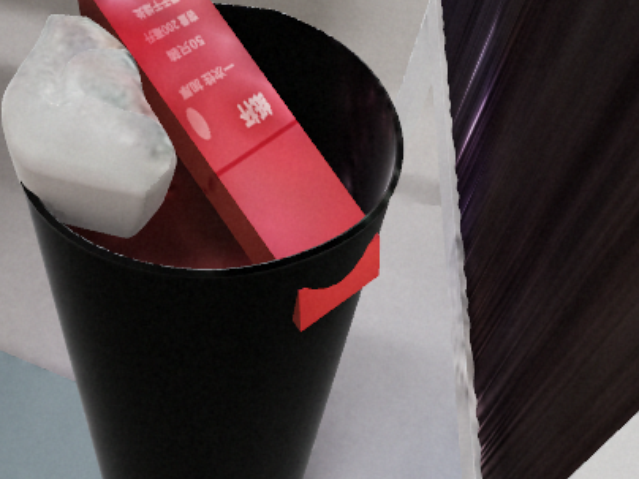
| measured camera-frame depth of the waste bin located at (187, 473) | 55 cm. |
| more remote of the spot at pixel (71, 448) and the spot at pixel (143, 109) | The spot at pixel (71, 448). |
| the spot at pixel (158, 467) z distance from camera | 55 cm. |
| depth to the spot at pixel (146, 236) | 54 cm. |
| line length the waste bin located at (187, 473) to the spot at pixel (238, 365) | 11 cm. |
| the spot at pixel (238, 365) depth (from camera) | 49 cm. |
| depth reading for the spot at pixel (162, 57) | 51 cm. |
